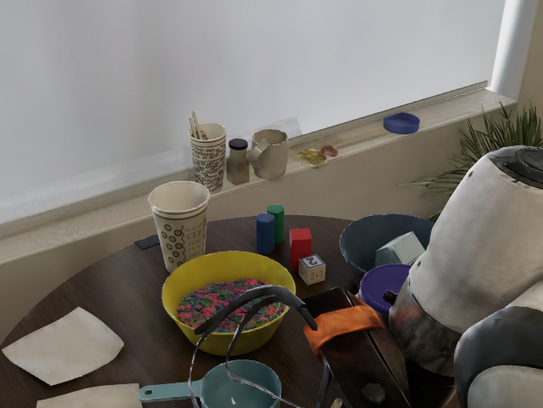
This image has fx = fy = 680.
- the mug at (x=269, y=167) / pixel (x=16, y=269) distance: 0.616 m.
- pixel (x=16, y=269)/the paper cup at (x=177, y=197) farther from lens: Pixel (x=16, y=269).
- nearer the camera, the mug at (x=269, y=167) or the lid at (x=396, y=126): The mug.
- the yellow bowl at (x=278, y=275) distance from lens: 0.935 m.
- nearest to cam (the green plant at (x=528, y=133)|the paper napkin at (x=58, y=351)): The paper napkin.
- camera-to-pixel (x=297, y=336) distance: 0.908 m.
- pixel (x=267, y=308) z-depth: 0.904 m.
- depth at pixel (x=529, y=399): 0.359 m.
